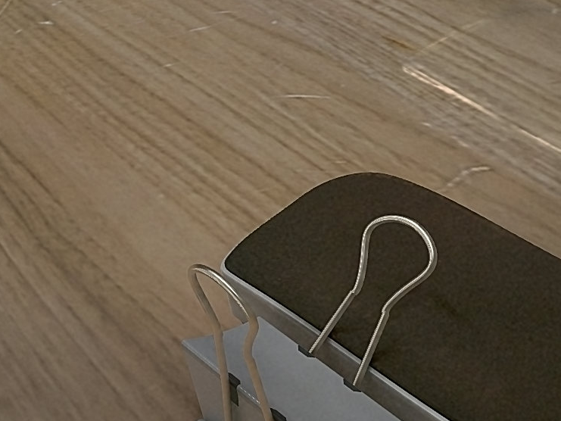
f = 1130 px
Estimate how far the spot at (372,107) lies from the spot at (375,130) in the physical scene. Answer in inches. Digits only.
0.6

what depth is the spot at (372,107) at
Answer in inches. Digits only.
15.6

Give me the depth of the grey paper clamp at pixel (241,394). Answer in inches. Digits only.
9.9

Along the viewing direction, how far away is the spot at (260,229) (inches)? Digits only.
12.0

For this image, determine the depth of the spot at (208,369). Answer in inches. Digits only.
10.3

How far is it from the spot at (280,269) over to the grey paper clamp at pixel (241,394) (inches)? Digits only.
1.9

